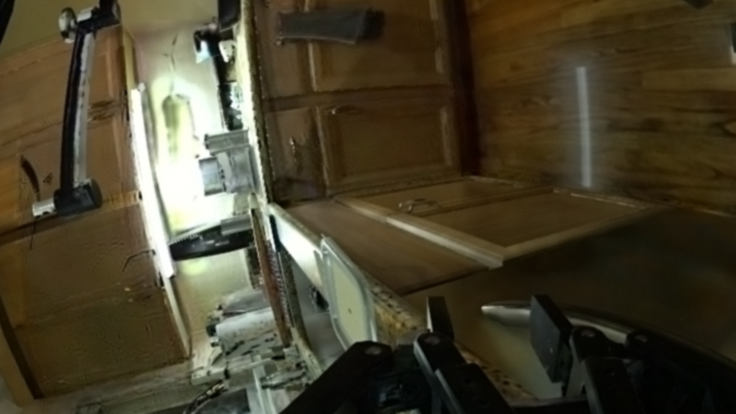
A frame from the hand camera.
Question: What move in the plane at right angles to the fingers makes the tool tip face the point at (606,326) head-on? No need to be exact.
Answer: Right: 11 centimetres / down: 5 centimetres.

Question: Tell me whether the jaws would still fall short of the clear food container at (335,283) once pushed 50 centimetres along their axis.
Answer: No.

Question: Quick check: fingertips to the point at (664,273), along the approach axis, how far? No need to be exact.
Answer: About 29 centimetres.

Question: how far ahead along the gripper direction is the point at (606,326)
No need to be exact.
Answer: About 9 centimetres.

Question: Checking: how far is the point at (432,285) from my camera right now? No need to be exact.
Answer: About 53 centimetres.

Question: The clear food container at (335,283) is on the left or the right of the end effector?
Answer: Left.

Question: Does the end effector need a leftward or rightward shift to align with the point at (664,273)?
Answer: Right.

